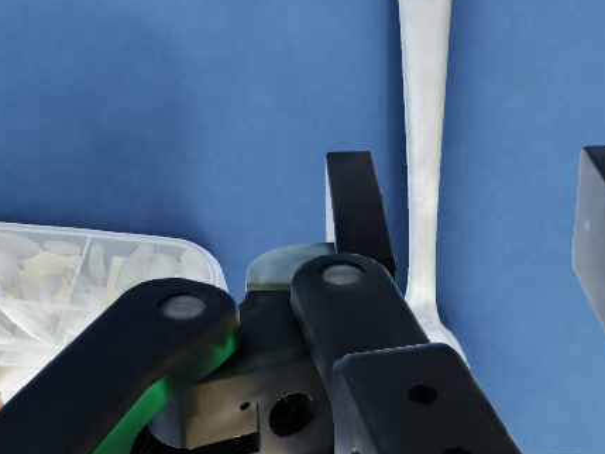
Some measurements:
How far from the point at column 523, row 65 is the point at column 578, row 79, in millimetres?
About 14 mm apart.
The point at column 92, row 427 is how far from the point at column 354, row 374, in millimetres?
Just about 25 mm.
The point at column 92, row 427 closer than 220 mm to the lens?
Yes.
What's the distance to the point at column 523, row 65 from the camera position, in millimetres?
The camera is 249 mm from the point at column 523, row 65.
